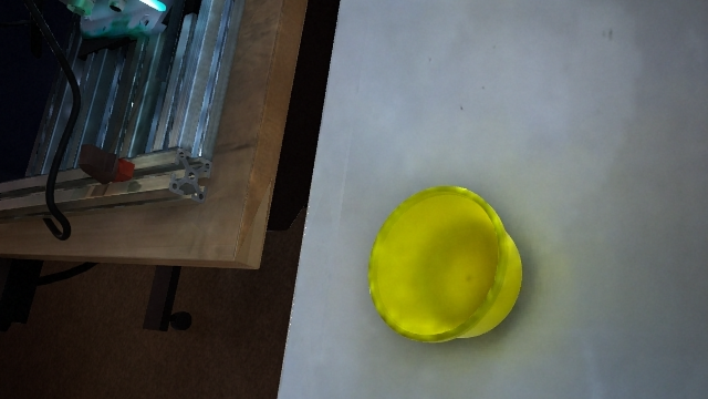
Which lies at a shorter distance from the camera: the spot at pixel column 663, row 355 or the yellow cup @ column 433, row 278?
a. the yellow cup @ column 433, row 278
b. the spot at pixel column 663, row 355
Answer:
b
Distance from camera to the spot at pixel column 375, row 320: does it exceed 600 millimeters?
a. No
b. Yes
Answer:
a
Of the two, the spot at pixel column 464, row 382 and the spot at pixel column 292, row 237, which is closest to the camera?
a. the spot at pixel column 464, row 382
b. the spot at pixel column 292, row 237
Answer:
a
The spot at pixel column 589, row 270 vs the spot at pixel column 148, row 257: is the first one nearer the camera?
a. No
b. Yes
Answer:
b
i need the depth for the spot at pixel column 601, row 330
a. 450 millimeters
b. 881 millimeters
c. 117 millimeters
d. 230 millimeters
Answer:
d
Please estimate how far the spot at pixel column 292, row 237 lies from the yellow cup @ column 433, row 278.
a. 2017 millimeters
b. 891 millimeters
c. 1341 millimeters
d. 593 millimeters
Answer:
c
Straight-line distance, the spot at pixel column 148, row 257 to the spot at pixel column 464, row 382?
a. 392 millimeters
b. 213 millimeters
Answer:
a
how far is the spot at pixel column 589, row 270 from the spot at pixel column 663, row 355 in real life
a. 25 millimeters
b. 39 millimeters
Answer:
b
